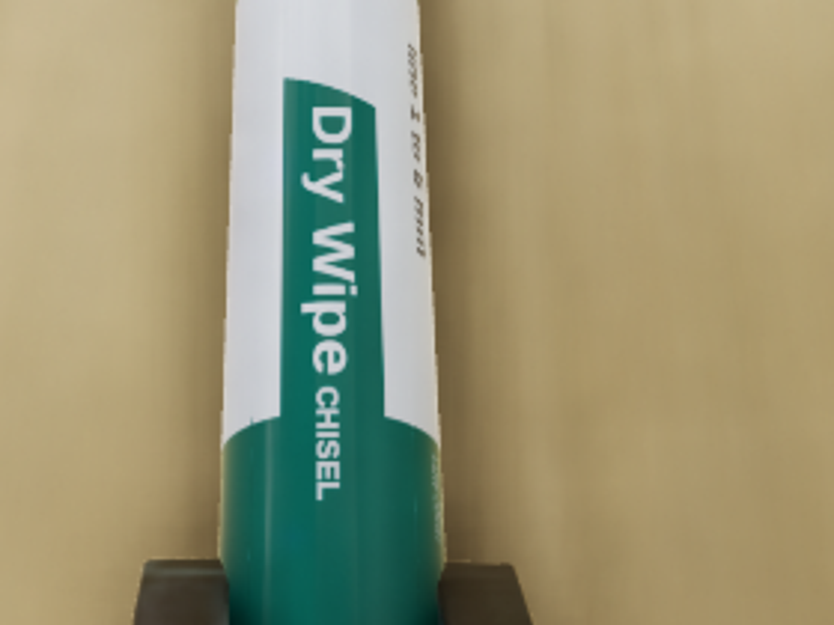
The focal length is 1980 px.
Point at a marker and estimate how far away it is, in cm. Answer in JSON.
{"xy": [349, 58], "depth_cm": 17.9}
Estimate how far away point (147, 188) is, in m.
0.196
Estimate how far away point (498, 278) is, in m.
0.191
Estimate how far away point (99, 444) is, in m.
0.183
